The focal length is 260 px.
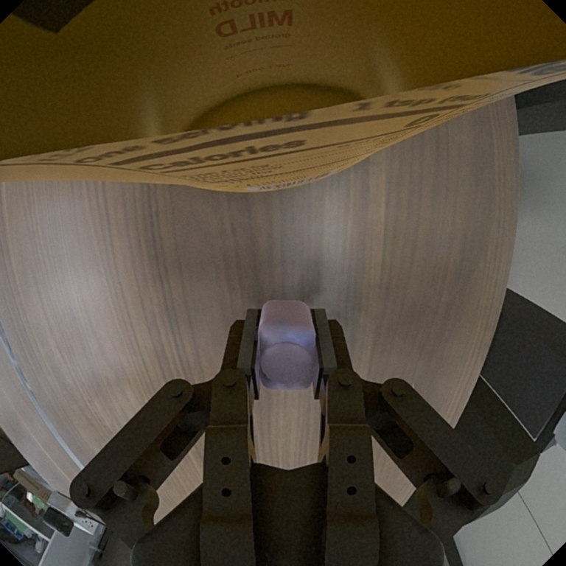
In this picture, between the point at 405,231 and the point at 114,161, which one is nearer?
the point at 114,161

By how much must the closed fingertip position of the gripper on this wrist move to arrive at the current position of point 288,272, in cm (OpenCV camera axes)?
(0.1, -2.9, 2.0)

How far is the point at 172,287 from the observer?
145mm

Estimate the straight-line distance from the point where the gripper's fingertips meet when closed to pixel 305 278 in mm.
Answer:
35

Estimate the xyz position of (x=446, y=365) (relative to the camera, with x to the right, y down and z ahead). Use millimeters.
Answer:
(122, 61, 164)

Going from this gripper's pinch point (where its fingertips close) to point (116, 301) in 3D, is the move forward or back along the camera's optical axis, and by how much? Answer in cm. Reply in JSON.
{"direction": "forward", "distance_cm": 2.7}

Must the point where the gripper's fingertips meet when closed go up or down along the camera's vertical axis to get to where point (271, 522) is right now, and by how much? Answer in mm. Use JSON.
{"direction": "down", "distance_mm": 36}

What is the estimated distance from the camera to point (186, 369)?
0.165 meters

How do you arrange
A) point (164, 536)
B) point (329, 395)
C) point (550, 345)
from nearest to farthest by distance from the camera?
point (164, 536) → point (329, 395) → point (550, 345)

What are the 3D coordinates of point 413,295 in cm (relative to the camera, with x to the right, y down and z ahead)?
(7.8, 0.7, 14.6)

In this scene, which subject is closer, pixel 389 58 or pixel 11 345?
pixel 389 58

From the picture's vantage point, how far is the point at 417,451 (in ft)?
0.213

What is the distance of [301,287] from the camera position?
0.475 ft

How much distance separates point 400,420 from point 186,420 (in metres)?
0.072

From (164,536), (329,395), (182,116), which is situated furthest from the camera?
(182,116)

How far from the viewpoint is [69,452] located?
22.8 centimetres

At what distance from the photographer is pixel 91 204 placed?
0.421ft

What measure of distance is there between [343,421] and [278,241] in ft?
0.307

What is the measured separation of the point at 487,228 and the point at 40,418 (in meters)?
0.503

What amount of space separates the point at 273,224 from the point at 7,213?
0.224 meters

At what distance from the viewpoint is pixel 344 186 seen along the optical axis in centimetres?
12.7

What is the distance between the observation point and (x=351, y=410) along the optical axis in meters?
0.075

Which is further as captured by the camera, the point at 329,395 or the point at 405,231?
the point at 405,231

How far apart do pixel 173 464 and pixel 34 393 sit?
28.3cm

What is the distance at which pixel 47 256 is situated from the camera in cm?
13.9

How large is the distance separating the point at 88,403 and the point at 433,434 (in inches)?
10.65

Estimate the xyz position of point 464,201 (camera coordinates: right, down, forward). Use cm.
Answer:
(10.8, -4.8, 12.6)
